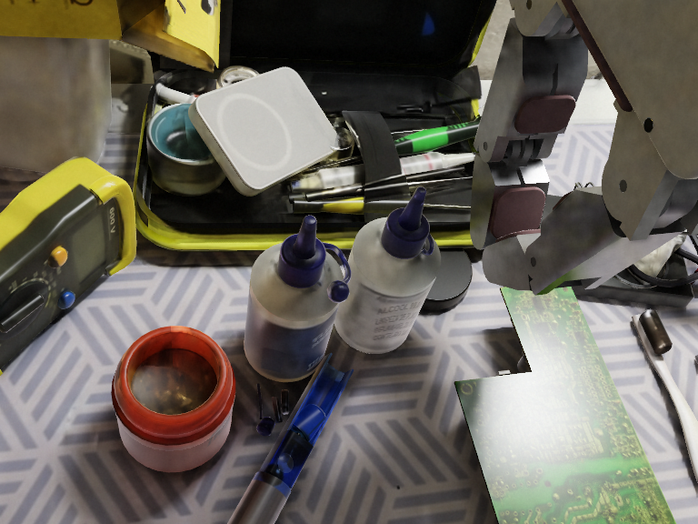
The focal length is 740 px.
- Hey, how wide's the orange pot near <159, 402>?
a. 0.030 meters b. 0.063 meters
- b.
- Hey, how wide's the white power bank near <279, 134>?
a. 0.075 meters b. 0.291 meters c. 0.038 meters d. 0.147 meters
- a.
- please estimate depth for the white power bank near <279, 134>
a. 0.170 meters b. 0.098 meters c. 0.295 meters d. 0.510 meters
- d.
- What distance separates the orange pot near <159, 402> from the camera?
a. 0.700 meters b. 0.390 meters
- b.
